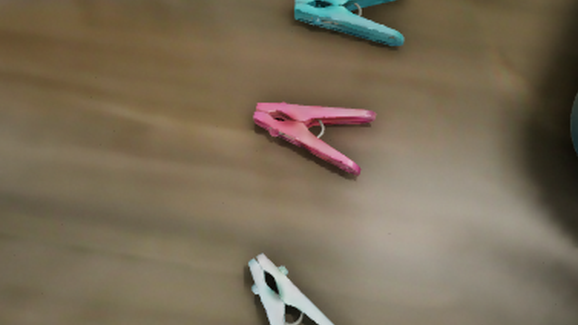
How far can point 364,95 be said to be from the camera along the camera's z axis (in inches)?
11.82

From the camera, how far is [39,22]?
317 millimetres

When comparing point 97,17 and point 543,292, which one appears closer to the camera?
point 543,292

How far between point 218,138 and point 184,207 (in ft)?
0.119

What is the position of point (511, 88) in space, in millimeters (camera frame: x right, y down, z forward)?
(110, -37, 298)

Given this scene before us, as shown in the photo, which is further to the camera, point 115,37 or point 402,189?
point 115,37

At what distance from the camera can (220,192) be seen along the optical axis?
0.291 m

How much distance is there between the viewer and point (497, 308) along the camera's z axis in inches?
10.76

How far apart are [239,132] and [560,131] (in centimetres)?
15.5

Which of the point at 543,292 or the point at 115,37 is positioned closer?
the point at 543,292

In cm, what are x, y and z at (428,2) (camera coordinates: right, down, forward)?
(7.2, -8.3, 31.1)

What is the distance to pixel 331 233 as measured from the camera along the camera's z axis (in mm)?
284

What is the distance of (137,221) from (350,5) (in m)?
0.147

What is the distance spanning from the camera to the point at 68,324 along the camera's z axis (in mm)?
280

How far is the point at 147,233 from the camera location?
288 mm

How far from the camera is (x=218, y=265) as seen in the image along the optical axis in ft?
0.928

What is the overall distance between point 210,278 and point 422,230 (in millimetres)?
98
